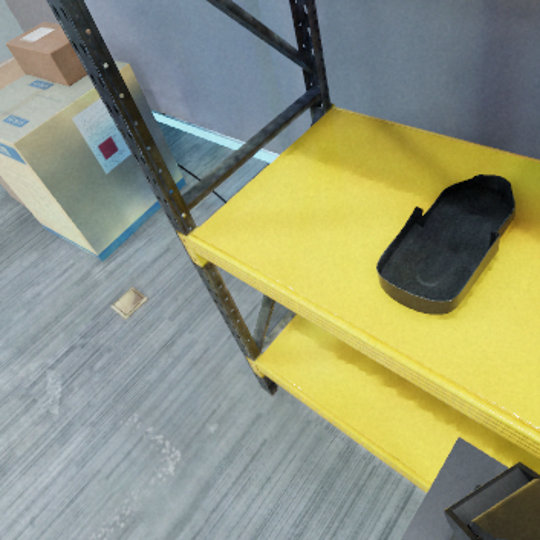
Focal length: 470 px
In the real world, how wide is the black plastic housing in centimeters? 15.5
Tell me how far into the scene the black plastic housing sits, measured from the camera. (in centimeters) 79.4
